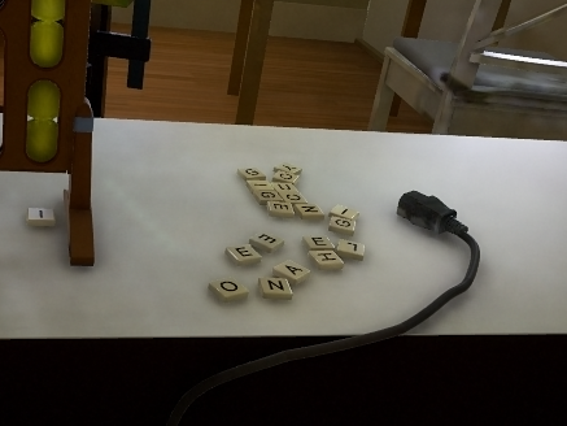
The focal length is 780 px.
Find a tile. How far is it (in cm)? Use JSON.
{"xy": [293, 270], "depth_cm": 51.4}
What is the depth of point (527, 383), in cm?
51.9
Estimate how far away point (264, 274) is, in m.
0.52
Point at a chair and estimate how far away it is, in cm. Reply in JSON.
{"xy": [497, 90], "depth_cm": 163.1}
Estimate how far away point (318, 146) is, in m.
0.75
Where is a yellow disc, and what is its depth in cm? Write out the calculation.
Position in the image: (47, 33)
Opposite edges: (44, 67), (48, 22)
Apparent span = √((48 - 44)² + (67 - 22)²) = 45 px
Physical span ≈ 2.8 cm
Depth = focal length × physical span / apparent span = 780 × 2.8 / 45 = 48.5 cm
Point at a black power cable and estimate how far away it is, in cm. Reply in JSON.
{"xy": [427, 207], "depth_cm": 60.0}
